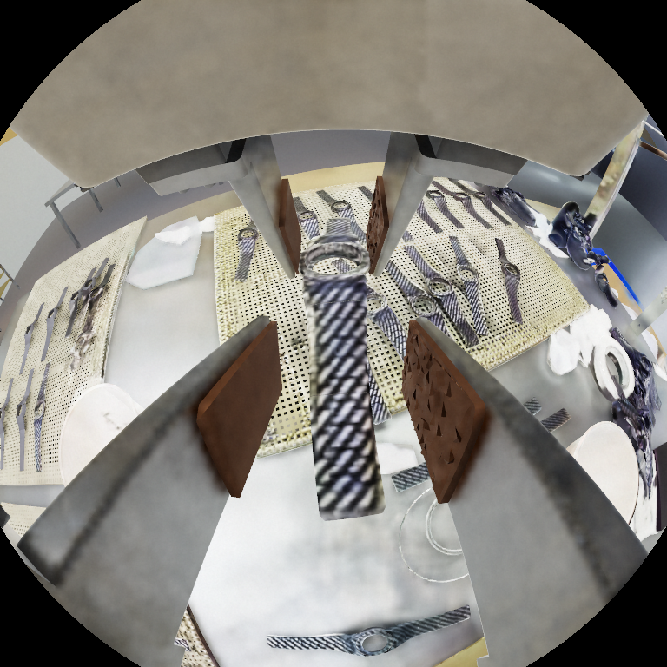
Q1. Estimate the camera's range to the translucent plastic sheet at (x=162, y=267). Use metres. Just the number.
A1. 0.414

Q2. Based on this photo, what's the distance between the translucent plastic sheet at (x=162, y=267) and the white crumpled tissue at (x=580, y=352), in metres? Just the number.
A2. 0.733

Q3. What's the distance to the striped watch strap at (x=334, y=329) from the camera position, in metres? Just the number.
A3. 0.099

